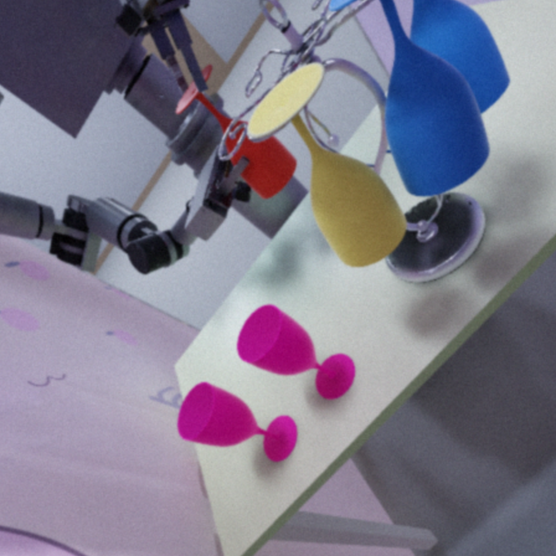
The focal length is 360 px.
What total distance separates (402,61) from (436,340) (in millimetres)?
307

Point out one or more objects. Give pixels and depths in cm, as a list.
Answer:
- blue wine glass [444, 118]: 32.3 cm
- silver metal wine glass rack [418, 260]: 53.3 cm
- yellow wine glass [356, 226]: 36.0 cm
- pink wine glass [215, 411]: 44.4 cm

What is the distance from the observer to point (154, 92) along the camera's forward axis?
0.773 m

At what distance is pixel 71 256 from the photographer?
0.875 meters

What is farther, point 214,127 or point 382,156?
point 214,127

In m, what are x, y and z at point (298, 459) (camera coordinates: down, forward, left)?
(0.282, 0.509, -0.032)

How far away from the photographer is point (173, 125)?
0.811 m

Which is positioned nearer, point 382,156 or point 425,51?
point 425,51

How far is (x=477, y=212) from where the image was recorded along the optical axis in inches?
19.98

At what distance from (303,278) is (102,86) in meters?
0.477

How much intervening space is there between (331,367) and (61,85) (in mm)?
646

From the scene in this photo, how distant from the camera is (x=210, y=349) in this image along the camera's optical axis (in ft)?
2.804

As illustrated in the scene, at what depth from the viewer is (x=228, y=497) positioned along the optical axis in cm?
56.5

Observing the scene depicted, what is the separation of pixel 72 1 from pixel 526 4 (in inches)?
28.88

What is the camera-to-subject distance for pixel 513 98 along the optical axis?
23.63 inches

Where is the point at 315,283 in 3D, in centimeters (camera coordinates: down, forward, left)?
(2.3, 70.3, -7.4)

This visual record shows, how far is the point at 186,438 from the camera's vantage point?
456mm

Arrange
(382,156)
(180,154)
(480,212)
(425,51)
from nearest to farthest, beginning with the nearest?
(425,51)
(382,156)
(480,212)
(180,154)
